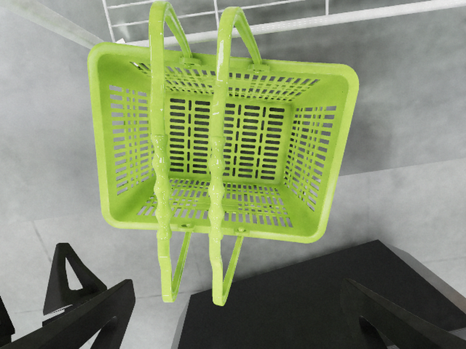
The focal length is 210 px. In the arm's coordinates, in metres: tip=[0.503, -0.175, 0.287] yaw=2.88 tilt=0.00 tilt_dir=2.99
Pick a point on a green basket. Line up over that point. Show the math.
Green basket: at (312, 225)
Spot straight below the gripper: (235, 153)
Error right in the picture ≈ 0.124 m
Error up in the picture ≈ -0.091 m
Picture right, in the arm's axes = (cos(yaw), sin(yaw)) = (cos(2.88), sin(2.88)) = (-0.966, 0.259)
Picture up, in the arm's axes = (-sin(yaw), cos(yaw)) = (-0.259, -0.966)
Move = error right * picture right + error up * picture up = 0.124 * (-0.966, 0.259) + (-0.091) * (-0.259, -0.966) = (-0.096, 0.120) m
Goal = tip + move = (0.503, -0.175) + (-0.096, 0.120) = (0.407, -0.055) m
Length of the move = sqrt((-0.096)^2 + 0.120^2) = 0.154 m
Already lined up (within 0.02 m)? 0.154 >= 0.02, so no
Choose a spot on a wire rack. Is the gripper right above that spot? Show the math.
Wire rack: at (293, 24)
Spot straight below the gripper: (235, 153)
Error right in the picture ≈ 0.089 m
Error up in the picture ≈ 0.211 m
Picture right, in the arm's axes = (cos(yaw), sin(yaw)) = (cos(2.88), sin(2.88)) = (-0.966, 0.259)
Picture up, in the arm's axes = (-sin(yaw), cos(yaw)) = (-0.259, -0.966)
Move = error right * picture right + error up * picture up = 0.089 * (-0.966, 0.259) + 0.211 * (-0.259, -0.966) = (-0.141, -0.181) m
Goal = tip + move = (0.503, -0.175) + (-0.141, -0.181) = (0.362, -0.356) m
Length of the move = sqrt((-0.141)^2 + (-0.181)^2) = 0.229 m
Lined up (within 0.02 m)? 0.229 >= 0.02, so no
